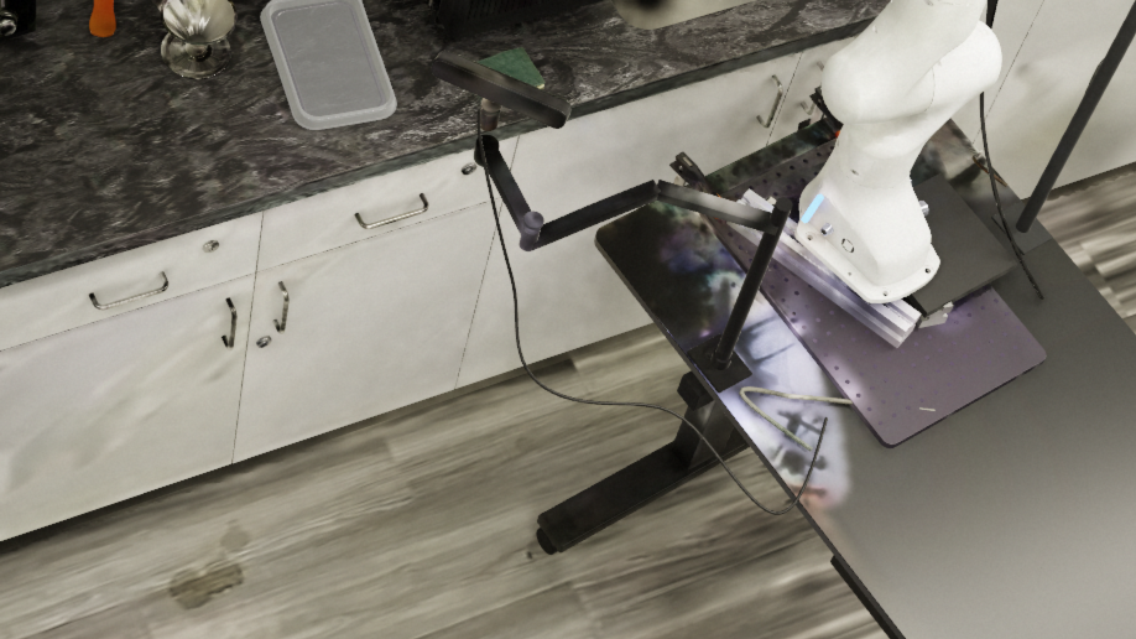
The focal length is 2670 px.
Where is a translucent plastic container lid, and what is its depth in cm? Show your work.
Position in the image: (352, 89)
Edge pixels: (279, 75), (375, 43)
Size in the image = √((375 - 279)² + (75 - 43)²) = 101 px
True size ≈ 14.8 cm
Depth = focal length · true size / size in the image = 2670 · 14.8 / 101 = 391.2 cm
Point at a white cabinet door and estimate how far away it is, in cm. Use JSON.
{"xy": [329, 343], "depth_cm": 411.9}
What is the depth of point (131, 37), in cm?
376.0
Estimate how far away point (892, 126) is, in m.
3.587
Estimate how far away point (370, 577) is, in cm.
435.8
